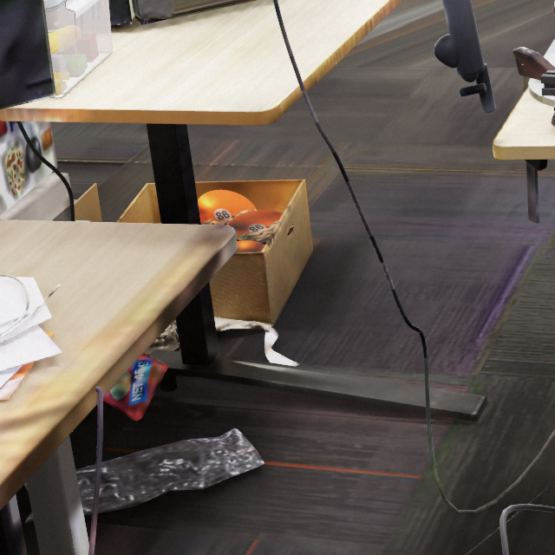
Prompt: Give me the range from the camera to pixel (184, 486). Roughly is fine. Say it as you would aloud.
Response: Three hundred two centimetres

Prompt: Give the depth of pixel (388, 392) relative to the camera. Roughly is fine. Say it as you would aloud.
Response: Three hundred twenty-one centimetres

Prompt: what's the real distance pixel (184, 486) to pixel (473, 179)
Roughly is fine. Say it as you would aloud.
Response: One hundred forty-nine centimetres

